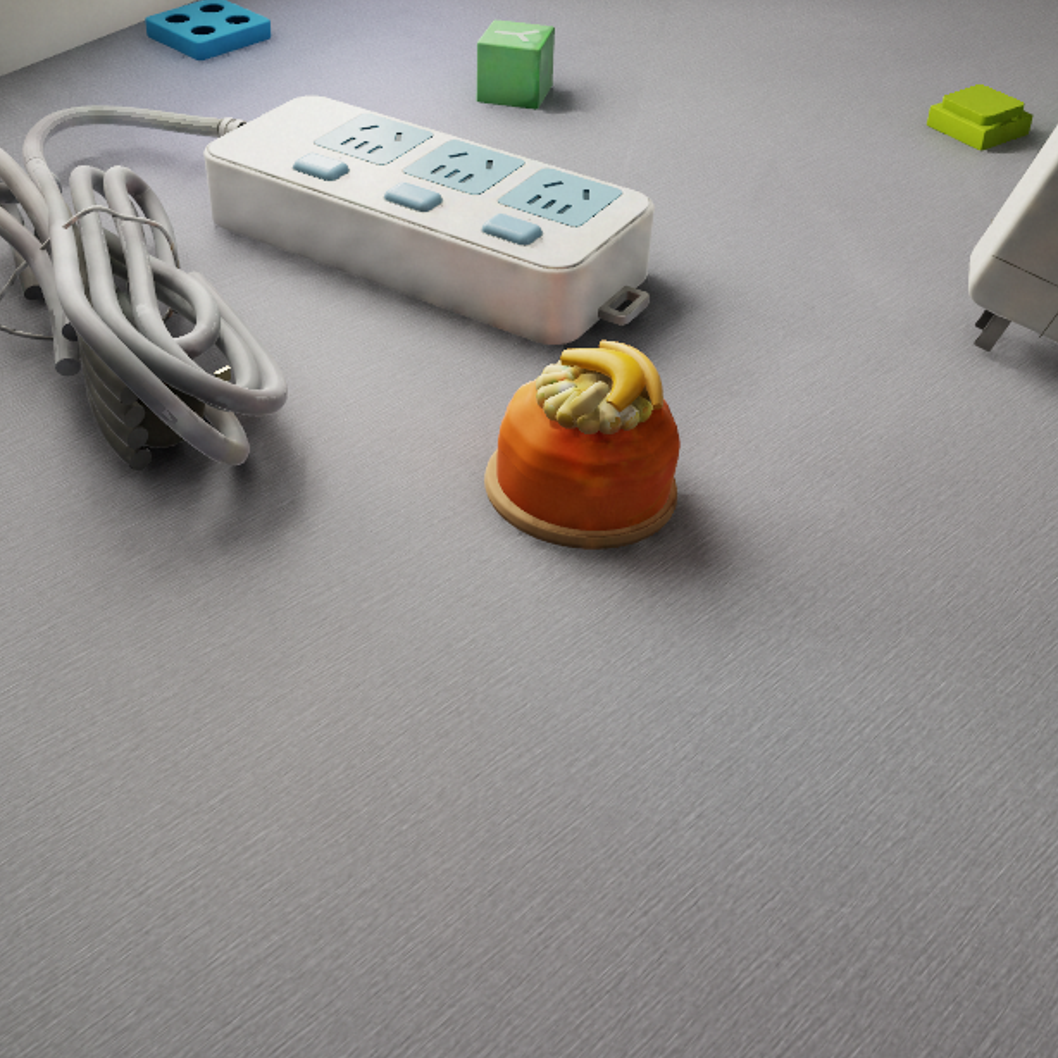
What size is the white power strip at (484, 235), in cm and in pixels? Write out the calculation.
True span ≈ 17.2 cm
Opposite edges: (205, 151), (640, 283)
Span in pixels = sqrt((640 - 205)^2 + (283 - 151)^2) = 455 px
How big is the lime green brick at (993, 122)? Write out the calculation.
True span ≈ 3.9 cm
Opposite edges: (942, 100), (1024, 136)
Span in pixels = sqrt((1024 - 942)^2 + (136 - 100)^2) = 90 px
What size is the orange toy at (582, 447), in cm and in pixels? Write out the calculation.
True span ≈ 5.9 cm
Opposite edges: (577, 547), (589, 348)
Span in pixels = sqrt((589 - 577)^2 + (547 - 348)^2) = 199 px
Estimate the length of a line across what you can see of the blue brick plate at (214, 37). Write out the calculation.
True span ≈ 5.1 cm
Opposite edges: (159, 43), (258, 13)
Span in pixels = sqrt((258 - 159)^2 + (43 - 13)^2) = 103 px
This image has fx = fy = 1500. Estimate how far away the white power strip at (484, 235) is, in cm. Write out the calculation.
Depth = focal length * true span / span in pixels = 1500 * 17.2 / 455 = 56.7 cm
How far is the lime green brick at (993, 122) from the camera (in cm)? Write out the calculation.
Depth = focal length * true span / span in pixels = 1500 * 3.9 / 90 = 65.0 cm
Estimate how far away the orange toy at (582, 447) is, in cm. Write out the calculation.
Depth = focal length * true span / span in pixels = 1500 * 5.9 / 199 = 44.5 cm
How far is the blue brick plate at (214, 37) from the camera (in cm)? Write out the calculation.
Depth = focal length * true span / span in pixels = 1500 * 5.1 / 103 = 74.3 cm
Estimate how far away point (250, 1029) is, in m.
0.310
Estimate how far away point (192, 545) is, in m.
0.433
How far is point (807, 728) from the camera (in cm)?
38.0
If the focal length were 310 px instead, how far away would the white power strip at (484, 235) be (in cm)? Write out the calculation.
Depth = focal length * true span / span in pixels = 310 * 17.2 / 455 = 11.7 cm
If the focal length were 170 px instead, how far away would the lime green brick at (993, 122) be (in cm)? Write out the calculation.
Depth = focal length * true span / span in pixels = 170 * 3.9 / 90 = 7.4 cm
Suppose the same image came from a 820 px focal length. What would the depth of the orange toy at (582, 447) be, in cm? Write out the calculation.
Depth = focal length * true span / span in pixels = 820 * 5.9 / 199 = 24.3 cm
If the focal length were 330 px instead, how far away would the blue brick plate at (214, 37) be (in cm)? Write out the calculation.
Depth = focal length * true span / span in pixels = 330 * 5.1 / 103 = 16.3 cm
